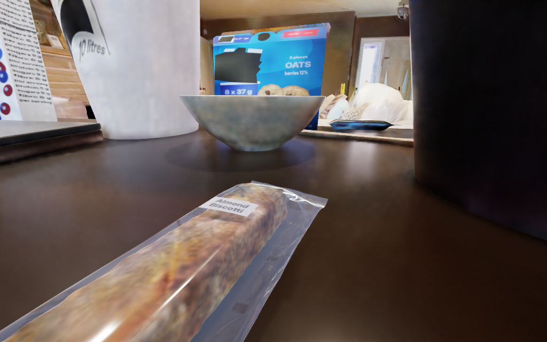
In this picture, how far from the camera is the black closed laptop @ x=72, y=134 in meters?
0.270 metres
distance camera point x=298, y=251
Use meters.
0.095 metres
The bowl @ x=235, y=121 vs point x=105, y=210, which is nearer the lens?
point x=105, y=210
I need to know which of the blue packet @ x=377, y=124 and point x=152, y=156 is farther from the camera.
the blue packet @ x=377, y=124
